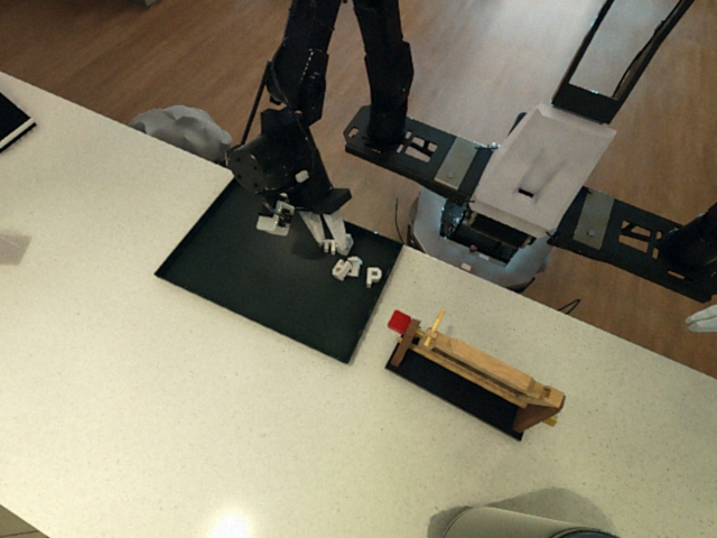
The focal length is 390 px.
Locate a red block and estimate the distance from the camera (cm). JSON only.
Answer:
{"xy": [399, 322], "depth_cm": 51.3}

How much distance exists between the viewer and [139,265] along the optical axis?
65.3cm

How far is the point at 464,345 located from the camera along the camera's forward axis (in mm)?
465

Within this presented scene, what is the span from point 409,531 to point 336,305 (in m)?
0.33

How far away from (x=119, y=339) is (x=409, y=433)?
456mm

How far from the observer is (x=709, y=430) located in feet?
1.89

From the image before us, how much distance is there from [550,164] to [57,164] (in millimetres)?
914

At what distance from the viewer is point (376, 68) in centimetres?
68.9

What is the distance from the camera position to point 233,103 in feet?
6.75

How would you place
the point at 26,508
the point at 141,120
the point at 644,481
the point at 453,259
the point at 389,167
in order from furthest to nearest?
the point at 141,120, the point at 453,259, the point at 389,167, the point at 644,481, the point at 26,508

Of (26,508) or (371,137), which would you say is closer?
(26,508)

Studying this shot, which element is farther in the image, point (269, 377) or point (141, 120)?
point (141, 120)

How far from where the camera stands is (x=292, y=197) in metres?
0.55

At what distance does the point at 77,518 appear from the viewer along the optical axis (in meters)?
0.48

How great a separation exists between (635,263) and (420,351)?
50.3cm

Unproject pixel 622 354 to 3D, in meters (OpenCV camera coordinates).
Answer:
(0.427, 0.139, 0.628)

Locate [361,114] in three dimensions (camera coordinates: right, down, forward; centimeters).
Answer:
(0.7, -36.0, 90.6)

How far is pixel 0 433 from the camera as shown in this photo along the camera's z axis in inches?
20.40
